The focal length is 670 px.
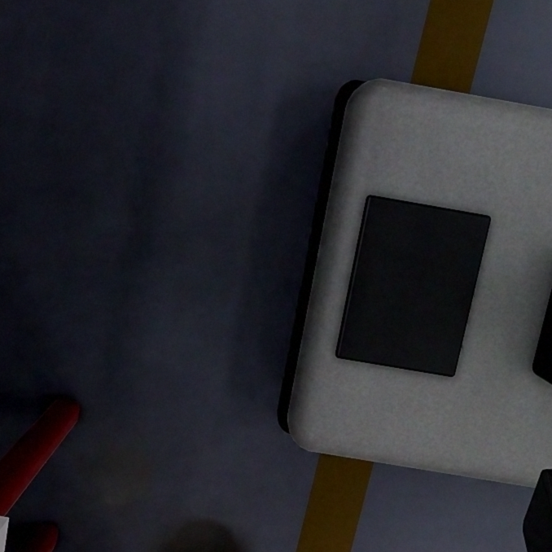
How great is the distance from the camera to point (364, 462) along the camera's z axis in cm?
103.4

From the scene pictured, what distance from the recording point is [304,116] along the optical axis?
0.970 m

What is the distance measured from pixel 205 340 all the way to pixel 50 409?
24.7 centimetres

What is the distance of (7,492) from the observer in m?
0.701

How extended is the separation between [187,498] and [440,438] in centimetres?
42.4

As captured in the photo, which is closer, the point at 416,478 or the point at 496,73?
the point at 496,73

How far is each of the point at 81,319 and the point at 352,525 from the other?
1.750ft

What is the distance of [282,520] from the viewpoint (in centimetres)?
104.2

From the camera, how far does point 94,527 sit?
1.032m

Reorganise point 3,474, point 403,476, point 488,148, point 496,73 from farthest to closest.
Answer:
point 403,476, point 496,73, point 488,148, point 3,474

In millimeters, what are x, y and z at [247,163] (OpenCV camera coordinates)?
(-41, -162, 974)

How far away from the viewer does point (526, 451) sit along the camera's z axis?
0.843 meters

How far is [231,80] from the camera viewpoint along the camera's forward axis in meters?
0.960

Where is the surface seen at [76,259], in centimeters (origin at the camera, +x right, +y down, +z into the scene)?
(-29.6, -2.4, 98.1)

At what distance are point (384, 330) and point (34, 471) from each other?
461 mm

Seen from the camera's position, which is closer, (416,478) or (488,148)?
(488,148)

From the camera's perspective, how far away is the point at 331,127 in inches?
35.08
